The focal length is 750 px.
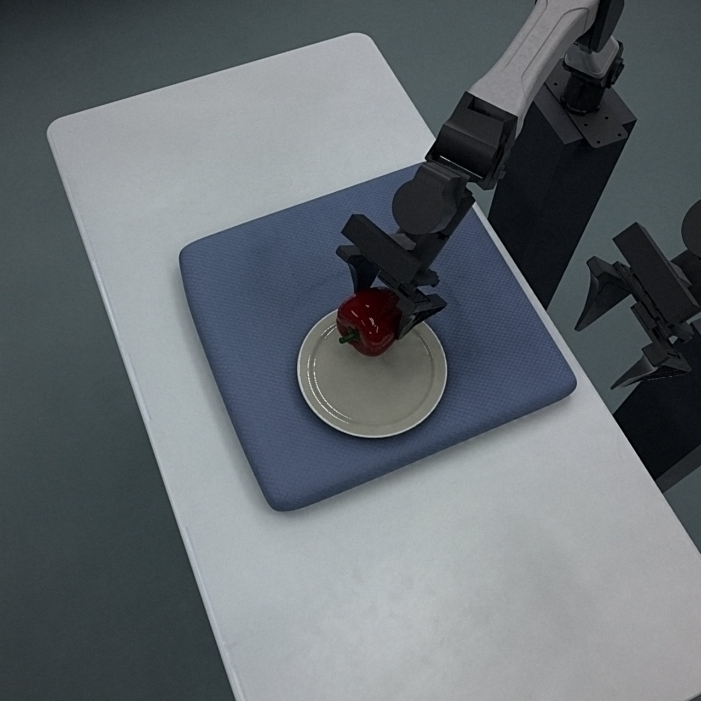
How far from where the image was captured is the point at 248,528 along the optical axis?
94.4 cm

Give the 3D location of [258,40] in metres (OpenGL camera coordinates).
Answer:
(-0.291, 0.978, -2.357)

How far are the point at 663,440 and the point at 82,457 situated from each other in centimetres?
125.3

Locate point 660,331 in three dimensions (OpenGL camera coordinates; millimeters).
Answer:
(286, 17, -690)

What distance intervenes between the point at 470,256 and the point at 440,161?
0.830 ft

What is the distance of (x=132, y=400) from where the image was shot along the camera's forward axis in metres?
1.809

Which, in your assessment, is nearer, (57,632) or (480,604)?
(480,604)

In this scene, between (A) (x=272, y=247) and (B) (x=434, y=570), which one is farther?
(A) (x=272, y=247)

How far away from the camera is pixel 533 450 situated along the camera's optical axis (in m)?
0.990

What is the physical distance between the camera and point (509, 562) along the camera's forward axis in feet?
3.037

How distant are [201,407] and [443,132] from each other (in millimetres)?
483

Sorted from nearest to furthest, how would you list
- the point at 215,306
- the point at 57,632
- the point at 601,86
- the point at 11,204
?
the point at 215,306 → the point at 601,86 → the point at 57,632 → the point at 11,204

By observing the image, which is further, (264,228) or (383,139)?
(383,139)

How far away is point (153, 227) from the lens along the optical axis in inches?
45.28

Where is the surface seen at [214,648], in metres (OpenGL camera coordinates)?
(-0.284, -0.622, -1.559)

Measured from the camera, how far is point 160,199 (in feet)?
3.852

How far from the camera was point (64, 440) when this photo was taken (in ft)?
5.785

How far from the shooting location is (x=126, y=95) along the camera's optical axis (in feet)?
7.391

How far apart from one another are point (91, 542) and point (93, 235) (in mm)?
811

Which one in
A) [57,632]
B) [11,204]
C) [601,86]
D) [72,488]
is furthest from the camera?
[11,204]

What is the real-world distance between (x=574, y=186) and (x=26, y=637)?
1.428 m

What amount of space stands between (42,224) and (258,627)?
1518 mm

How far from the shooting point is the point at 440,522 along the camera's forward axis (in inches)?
37.30
